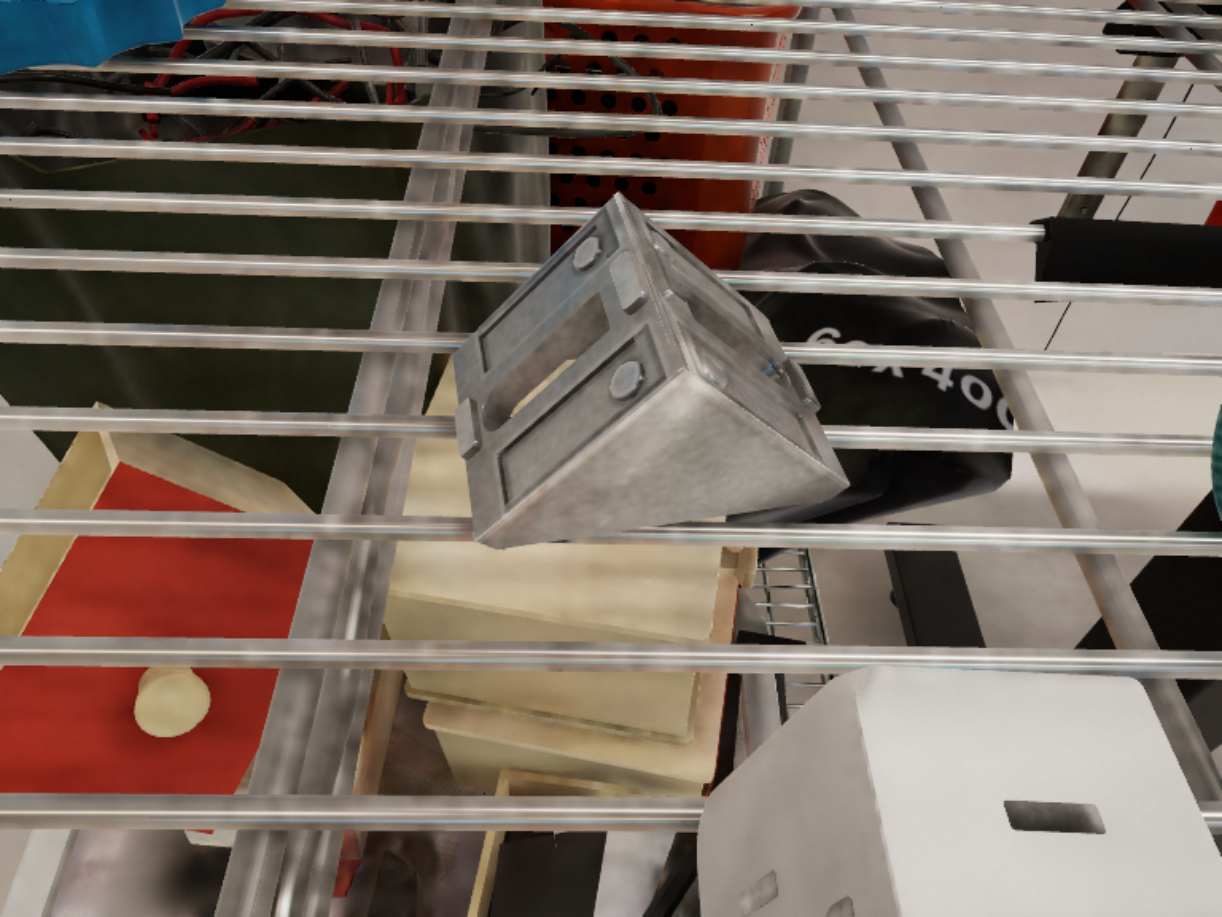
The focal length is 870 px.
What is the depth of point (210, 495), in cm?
30.6
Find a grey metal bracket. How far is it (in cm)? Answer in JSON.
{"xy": [712, 440], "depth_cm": 11.3}
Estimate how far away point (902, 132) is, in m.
0.208
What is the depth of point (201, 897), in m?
0.469
